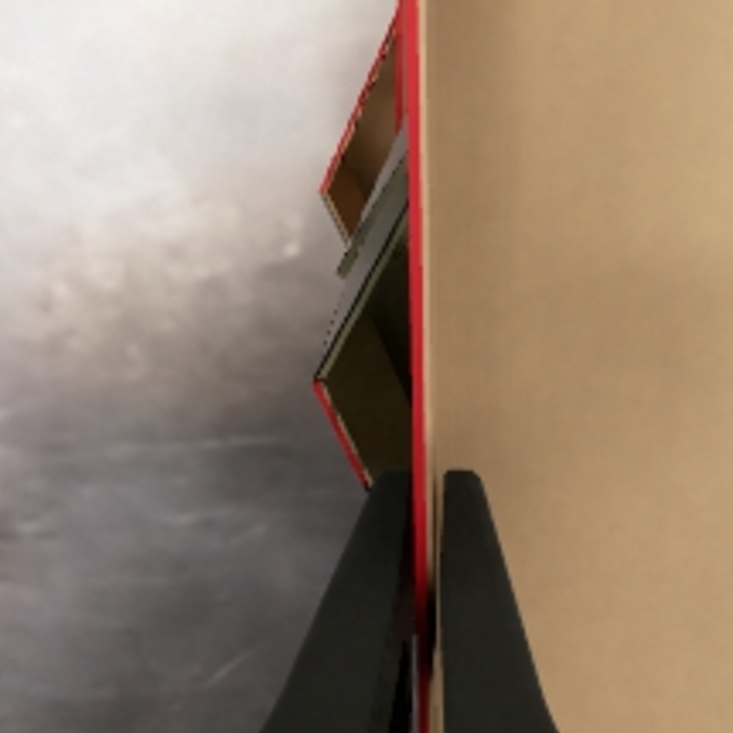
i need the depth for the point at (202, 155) In camera coordinates, the point at (202, 155) has a depth of 0.286 metres.
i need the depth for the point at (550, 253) In camera coordinates, the point at (550, 253) has a depth of 0.135 metres.
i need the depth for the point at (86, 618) In camera coordinates, the point at (86, 618) has a depth of 0.339 metres.
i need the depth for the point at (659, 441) In camera coordinates, the point at (659, 441) has a depth of 0.145 metres.
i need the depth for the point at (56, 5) In camera coordinates, the point at (56, 5) has a depth of 0.272 metres.
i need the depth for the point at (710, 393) In camera coordinates, the point at (710, 393) has a depth of 0.142 metres.
